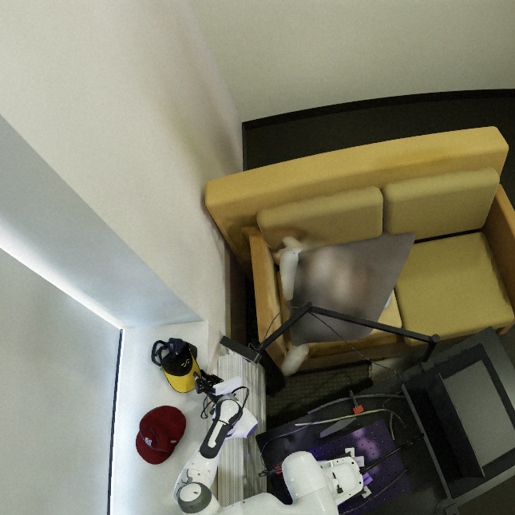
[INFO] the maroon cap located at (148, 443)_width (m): 0.18
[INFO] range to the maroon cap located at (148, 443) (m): 1.58
